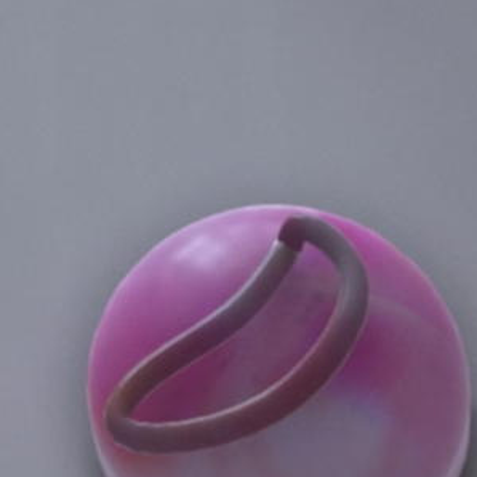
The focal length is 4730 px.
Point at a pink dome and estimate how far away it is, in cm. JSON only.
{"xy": [208, 367], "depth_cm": 56.6}
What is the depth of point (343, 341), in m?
0.555
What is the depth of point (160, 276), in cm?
57.7
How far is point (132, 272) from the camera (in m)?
0.584
